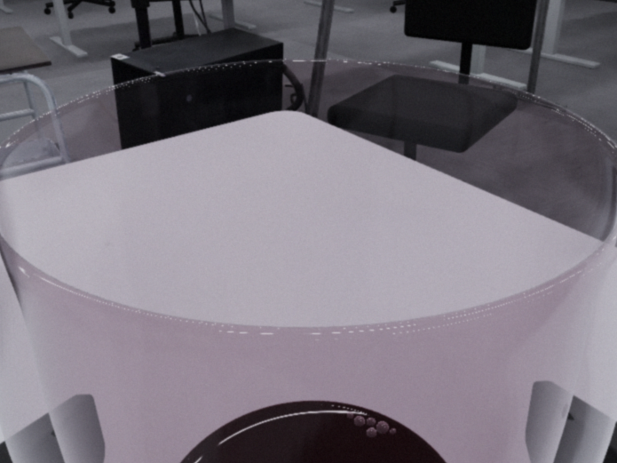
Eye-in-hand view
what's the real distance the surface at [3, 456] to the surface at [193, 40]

1.97 metres

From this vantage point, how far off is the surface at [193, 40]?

1.93 metres

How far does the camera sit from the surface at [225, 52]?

1.85 metres

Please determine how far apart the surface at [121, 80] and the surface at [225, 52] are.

0.31 metres

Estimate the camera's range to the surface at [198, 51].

1.85 metres

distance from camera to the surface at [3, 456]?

0.09 metres

